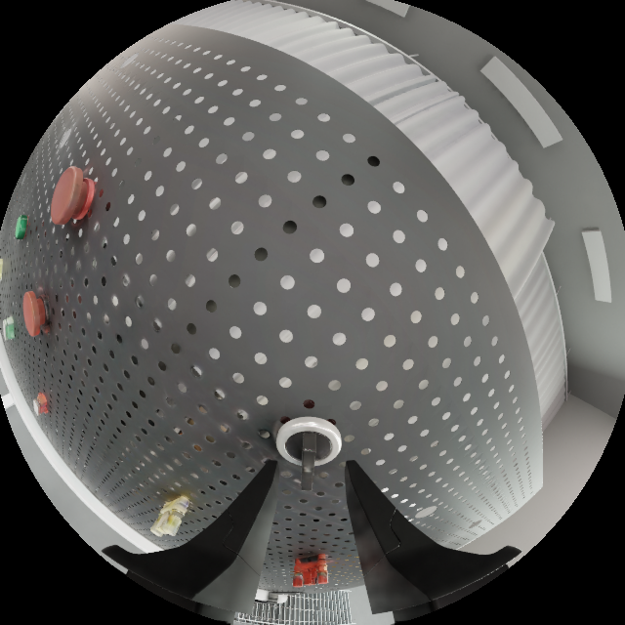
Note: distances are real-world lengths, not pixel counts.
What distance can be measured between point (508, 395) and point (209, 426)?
190 millimetres

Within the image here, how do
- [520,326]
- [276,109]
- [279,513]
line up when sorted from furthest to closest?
1. [279,513]
2. [520,326]
3. [276,109]

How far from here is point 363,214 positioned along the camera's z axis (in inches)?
3.27

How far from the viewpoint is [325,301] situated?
90mm

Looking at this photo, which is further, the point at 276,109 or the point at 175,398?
the point at 175,398

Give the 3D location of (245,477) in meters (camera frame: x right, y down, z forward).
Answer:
(-0.043, 0.107, 0.112)

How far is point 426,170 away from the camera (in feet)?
0.259

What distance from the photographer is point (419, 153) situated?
0.254 ft

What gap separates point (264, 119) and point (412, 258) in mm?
93

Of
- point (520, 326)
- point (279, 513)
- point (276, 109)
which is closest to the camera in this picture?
point (276, 109)

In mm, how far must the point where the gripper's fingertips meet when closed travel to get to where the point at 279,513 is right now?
95

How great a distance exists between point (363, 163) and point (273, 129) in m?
0.043

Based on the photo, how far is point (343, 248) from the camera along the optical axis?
86mm

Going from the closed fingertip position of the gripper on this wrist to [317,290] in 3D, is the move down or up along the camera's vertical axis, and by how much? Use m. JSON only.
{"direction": "up", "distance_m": 0.080}

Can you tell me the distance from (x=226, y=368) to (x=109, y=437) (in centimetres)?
15.7

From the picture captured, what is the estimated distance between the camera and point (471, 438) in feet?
0.349

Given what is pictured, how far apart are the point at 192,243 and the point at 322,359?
0.078 m

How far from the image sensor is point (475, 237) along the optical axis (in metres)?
0.084

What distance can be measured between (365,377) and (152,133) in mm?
175

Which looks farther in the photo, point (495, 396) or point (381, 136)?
point (495, 396)

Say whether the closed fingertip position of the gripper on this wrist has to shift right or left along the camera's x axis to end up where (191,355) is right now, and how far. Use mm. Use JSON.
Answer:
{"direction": "left", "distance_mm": 59}

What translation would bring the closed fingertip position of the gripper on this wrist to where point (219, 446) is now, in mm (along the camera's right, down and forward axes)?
(-55, 9, 23)

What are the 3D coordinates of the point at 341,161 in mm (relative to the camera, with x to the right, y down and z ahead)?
(12, -64, 79)

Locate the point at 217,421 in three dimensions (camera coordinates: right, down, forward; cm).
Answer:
(-5.2, 5.9, 10.3)

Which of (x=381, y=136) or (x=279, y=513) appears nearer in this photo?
(x=381, y=136)

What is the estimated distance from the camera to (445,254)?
0.282ft

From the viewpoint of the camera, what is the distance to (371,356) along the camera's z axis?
0.310 feet
